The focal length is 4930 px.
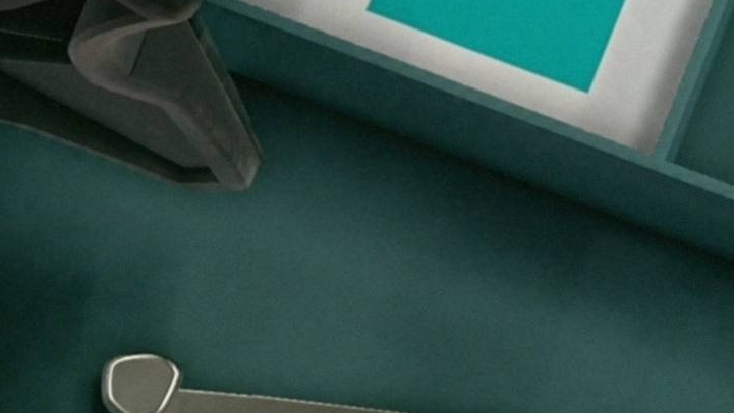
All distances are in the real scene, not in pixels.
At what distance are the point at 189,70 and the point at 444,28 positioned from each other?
0.075 m

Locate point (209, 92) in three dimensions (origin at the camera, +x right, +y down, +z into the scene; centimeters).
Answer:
(-1.7, -1.2, 53.5)

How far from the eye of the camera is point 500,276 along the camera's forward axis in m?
0.589

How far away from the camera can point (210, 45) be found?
53.0 cm

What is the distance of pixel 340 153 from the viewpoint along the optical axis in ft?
1.945

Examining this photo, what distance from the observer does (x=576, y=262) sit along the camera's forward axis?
589 mm

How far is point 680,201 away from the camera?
576mm

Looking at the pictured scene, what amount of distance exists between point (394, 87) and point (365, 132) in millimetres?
17

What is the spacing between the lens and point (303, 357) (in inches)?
23.04

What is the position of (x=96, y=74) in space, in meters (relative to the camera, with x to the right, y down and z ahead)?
(-0.027, -0.013, 0.497)

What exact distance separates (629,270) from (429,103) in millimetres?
33

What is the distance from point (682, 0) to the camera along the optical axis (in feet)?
1.957

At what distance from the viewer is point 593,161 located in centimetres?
57.5

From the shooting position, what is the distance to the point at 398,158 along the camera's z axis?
593 millimetres

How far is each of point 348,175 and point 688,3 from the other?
46mm

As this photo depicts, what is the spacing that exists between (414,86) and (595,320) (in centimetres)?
3.7

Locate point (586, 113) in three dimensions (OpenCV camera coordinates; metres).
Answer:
(0.026, -0.011, 0.592)

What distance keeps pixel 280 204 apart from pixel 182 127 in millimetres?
53
